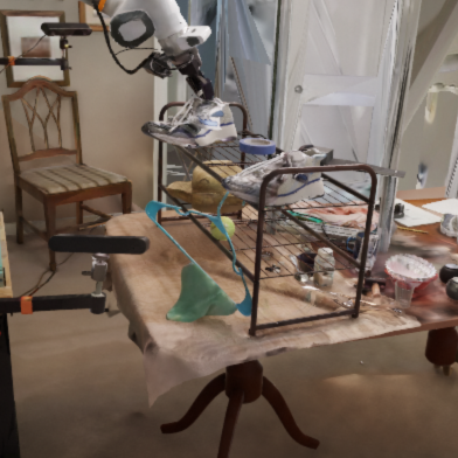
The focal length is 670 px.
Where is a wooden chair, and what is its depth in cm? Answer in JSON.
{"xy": [62, 181], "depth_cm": 347.5}
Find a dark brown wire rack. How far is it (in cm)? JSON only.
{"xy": [255, 306], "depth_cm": 154.6}
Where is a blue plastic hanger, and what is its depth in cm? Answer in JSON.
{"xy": [153, 208], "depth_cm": 170.5}
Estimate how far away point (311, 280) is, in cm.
190.8
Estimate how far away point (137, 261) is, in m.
1.930
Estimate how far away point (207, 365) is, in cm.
146.7
